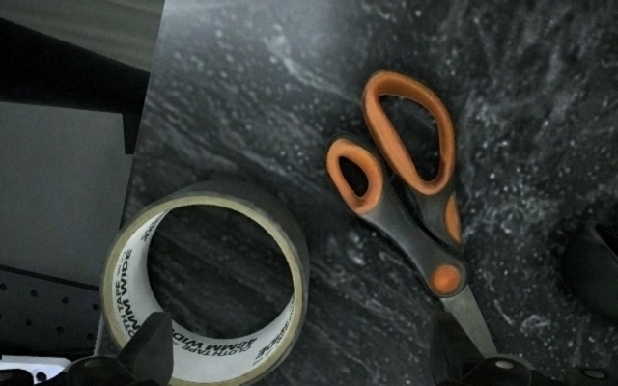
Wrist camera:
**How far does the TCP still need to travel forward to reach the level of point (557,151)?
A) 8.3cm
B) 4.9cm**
A

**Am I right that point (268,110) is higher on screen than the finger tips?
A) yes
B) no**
A

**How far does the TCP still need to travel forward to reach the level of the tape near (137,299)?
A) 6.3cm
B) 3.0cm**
A

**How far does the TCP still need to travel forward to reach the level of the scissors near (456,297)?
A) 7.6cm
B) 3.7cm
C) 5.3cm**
A

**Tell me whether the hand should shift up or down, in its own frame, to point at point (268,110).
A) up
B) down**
A

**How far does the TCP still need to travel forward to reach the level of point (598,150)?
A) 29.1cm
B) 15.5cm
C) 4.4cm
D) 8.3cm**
D

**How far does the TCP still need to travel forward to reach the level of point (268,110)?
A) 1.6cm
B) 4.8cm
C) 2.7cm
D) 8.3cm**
D

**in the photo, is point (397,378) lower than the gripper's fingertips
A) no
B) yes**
B

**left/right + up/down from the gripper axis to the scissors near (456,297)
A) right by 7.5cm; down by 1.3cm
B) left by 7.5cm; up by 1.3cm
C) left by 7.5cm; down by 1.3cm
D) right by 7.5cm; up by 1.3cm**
A

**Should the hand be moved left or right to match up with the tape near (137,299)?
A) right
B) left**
B

